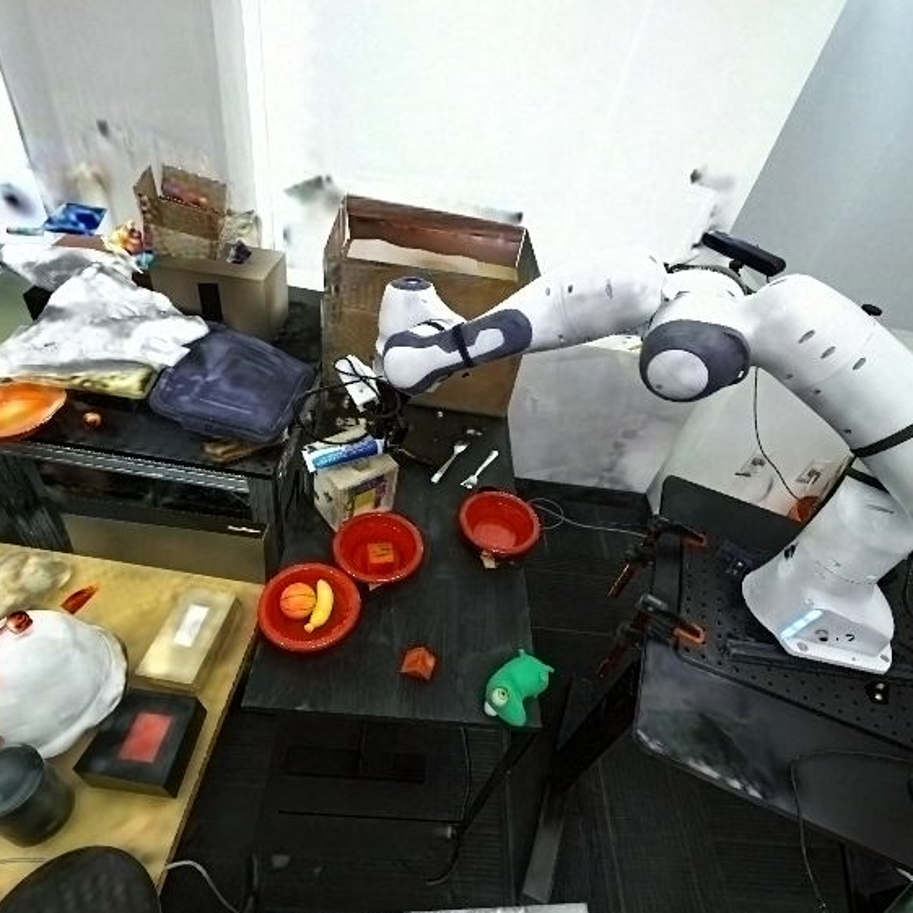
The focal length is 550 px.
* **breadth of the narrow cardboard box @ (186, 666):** 0.102 metres
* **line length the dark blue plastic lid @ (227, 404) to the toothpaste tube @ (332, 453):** 0.274 metres
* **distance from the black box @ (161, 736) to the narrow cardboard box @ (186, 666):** 0.105 metres
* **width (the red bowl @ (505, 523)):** 0.175 metres
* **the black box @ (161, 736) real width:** 0.124 metres
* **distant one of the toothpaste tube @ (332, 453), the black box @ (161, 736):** the toothpaste tube
